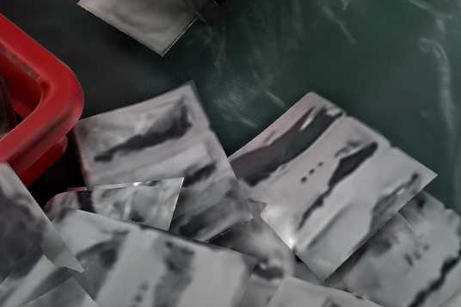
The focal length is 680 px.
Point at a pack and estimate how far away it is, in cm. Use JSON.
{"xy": [317, 190], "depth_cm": 29.6}
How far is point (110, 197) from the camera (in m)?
0.29
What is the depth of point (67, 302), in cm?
22.4
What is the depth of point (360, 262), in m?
0.28
